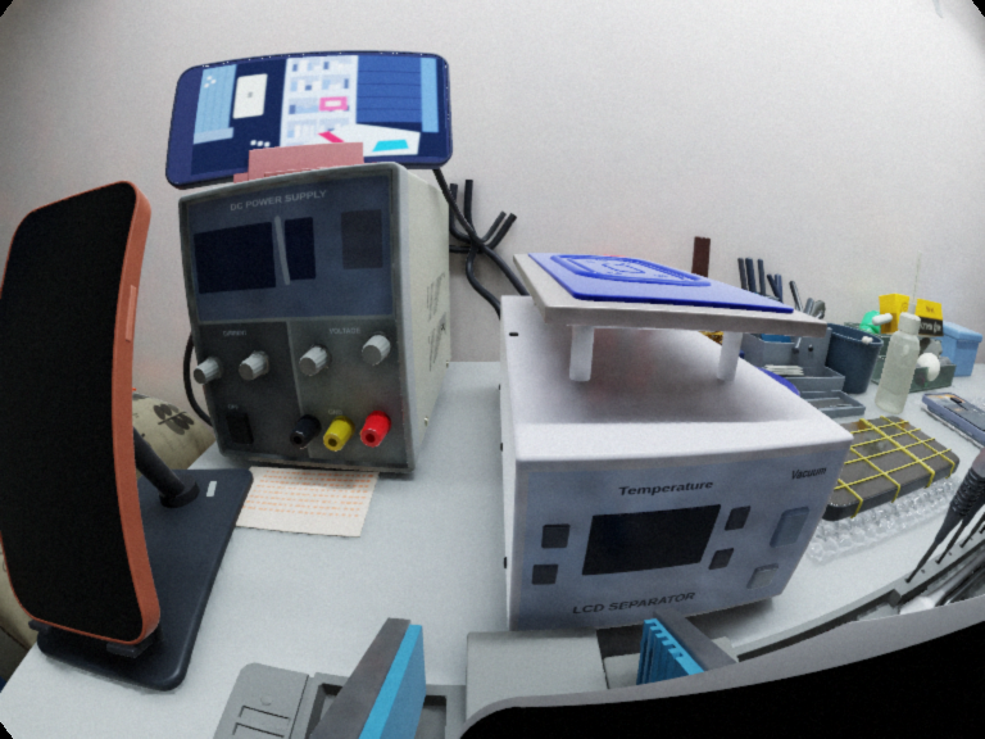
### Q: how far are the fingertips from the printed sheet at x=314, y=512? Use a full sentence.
The straight-line distance between the gripper tips and the printed sheet is 12.6 centimetres.

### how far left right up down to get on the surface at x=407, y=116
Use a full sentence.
The gripper is lined up with the surface at x=407, y=116 once it moves 5.9 centimetres to the left and 23.1 centimetres up.

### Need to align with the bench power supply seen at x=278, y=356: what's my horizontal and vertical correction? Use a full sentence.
To line the gripper up with the bench power supply seen at x=278, y=356, it should move 11.4 centimetres to the left and 9.1 centimetres up.

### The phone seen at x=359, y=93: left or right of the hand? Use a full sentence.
The side of the gripper that the phone seen at x=359, y=93 is on is the left.

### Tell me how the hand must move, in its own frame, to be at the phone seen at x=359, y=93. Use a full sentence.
Move the gripper 8.6 centimetres to the left, 24.2 centimetres up and 7.4 centimetres forward.

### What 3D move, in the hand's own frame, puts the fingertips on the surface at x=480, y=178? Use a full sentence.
Shift 2.1 centimetres to the left, 26.6 centimetres up and 20.9 centimetres forward.

